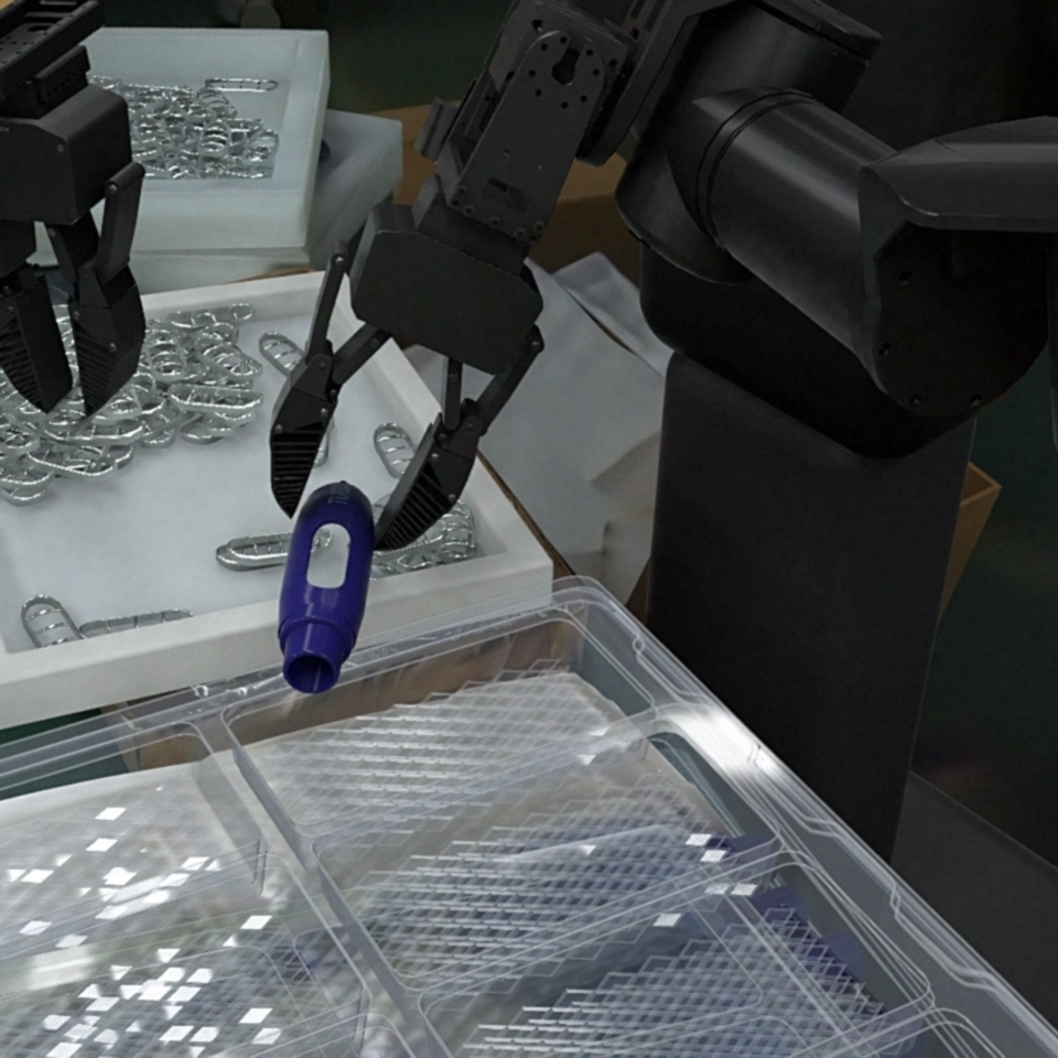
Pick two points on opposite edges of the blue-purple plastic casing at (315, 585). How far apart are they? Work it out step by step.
True size ≈ 3.7 cm
Edge pixels: (283, 580), (366, 593)
Apparent size = √((366 − 283)² + (593 − 580)²) = 84 px
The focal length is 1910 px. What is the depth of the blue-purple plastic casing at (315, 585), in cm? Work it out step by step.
Distance = focal length × true size ÷ apparent size = 1910 × 3.7 ÷ 84 = 84.1 cm
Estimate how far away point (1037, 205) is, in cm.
62.9
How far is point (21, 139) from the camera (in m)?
0.833
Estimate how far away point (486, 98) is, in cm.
89.0
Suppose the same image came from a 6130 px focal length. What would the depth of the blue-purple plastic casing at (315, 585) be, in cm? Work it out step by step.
Distance = focal length × true size ÷ apparent size = 6130 × 3.7 ÷ 84 = 270.0 cm
